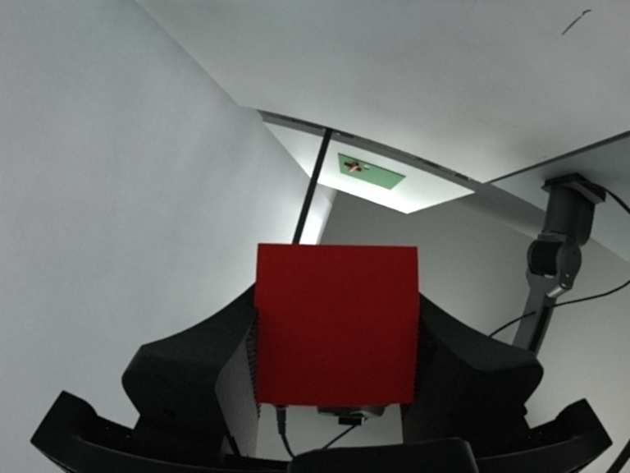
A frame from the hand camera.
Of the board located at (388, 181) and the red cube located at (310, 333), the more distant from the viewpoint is the board.
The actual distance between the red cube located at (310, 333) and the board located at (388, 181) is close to 36.4in.
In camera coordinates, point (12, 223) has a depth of 7.5in.
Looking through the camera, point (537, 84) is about 7.5in away.
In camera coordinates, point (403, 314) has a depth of 3.1in.
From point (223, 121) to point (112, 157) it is 12.5in.
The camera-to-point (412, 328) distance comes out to 3.1in.
